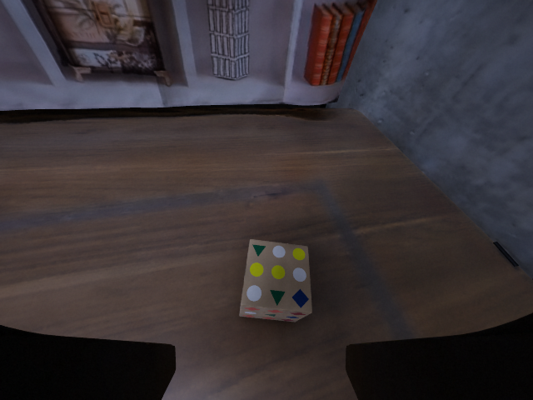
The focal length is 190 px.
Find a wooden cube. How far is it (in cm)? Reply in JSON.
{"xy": [276, 288], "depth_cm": 15.8}
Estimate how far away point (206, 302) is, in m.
0.195
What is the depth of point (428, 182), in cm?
36.1
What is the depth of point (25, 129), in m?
0.313
